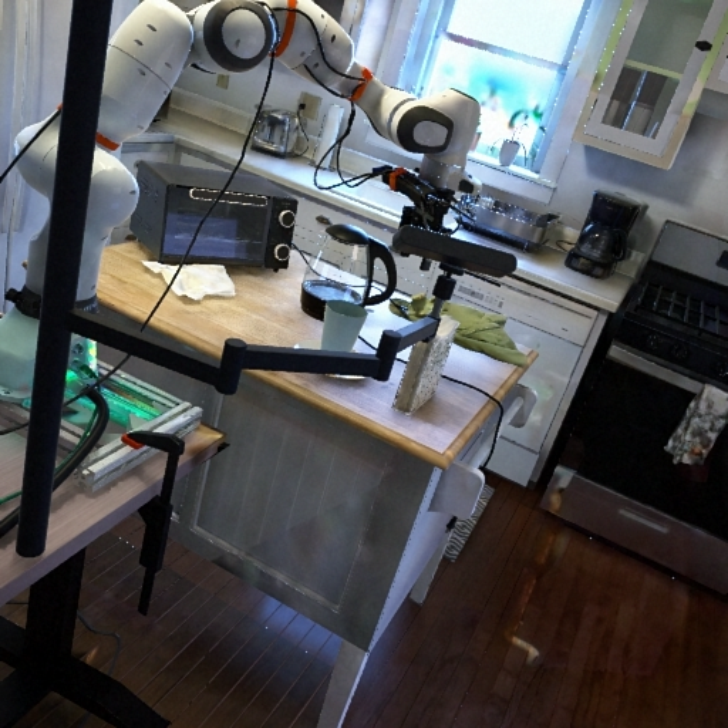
The depth at the coffee maker near <626, 211> is 9.6 ft.
The electric kettle near <334, 260> is at a depth of 5.5 ft.
From the lens, the light green cup near <343, 327> is about 4.8 ft away.
The difference in camera distance, the dish rack near <505, 221> minus point <125, 383>, is 5.7 ft.
Of the potted plant near <511, 151> and point <111, 78>, the camera is farther from the potted plant near <511, 151>.
The distance from the potted plant near <511, 151> to the dish rack near <505, 221> is 1.5 ft.
Between point <2, 192> and point <204, 479>, the one that lies farther from the camera is point <2, 192>.
The z-distance from the camera to point <464, 451> is 5.5 ft.
